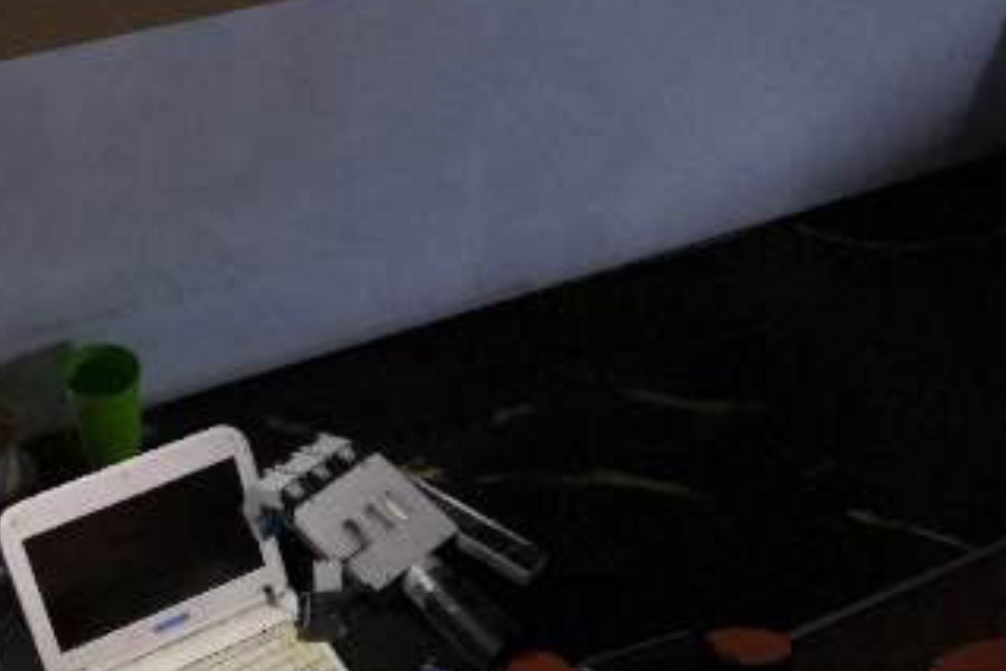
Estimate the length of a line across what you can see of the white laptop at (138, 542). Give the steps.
Real span ~ 22.3 cm
Opposite edges: (110, 468), (187, 667)
Span in pixels = sqrt((187 - 110)**2 + (667 - 468)**2) = 213 px
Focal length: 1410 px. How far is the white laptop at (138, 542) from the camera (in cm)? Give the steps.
Depth = focal length * real span / span in pixels = 1410 * 22.3 / 213 = 147.6 cm
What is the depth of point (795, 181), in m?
1.999
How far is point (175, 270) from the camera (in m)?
1.594
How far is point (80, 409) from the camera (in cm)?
154.5
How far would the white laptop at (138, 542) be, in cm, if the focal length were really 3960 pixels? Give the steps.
Depth = focal length * real span / span in pixels = 3960 * 22.3 / 213 = 414.6 cm
